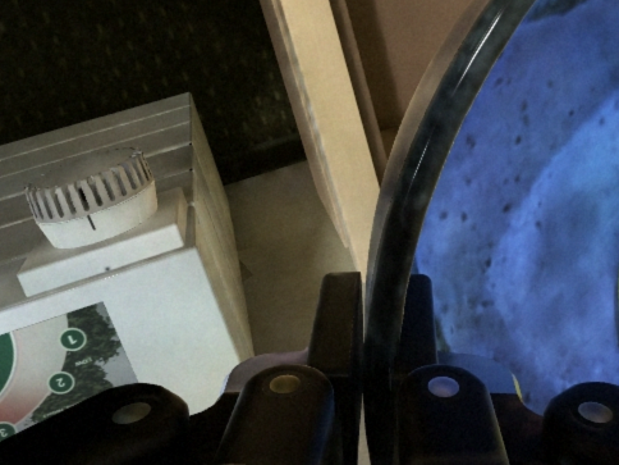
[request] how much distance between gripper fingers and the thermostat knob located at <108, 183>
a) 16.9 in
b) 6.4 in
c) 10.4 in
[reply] c)
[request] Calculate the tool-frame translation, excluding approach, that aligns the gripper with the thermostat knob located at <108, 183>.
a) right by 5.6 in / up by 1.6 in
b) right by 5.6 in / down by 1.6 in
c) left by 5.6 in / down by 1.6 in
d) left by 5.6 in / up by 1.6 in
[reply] c)
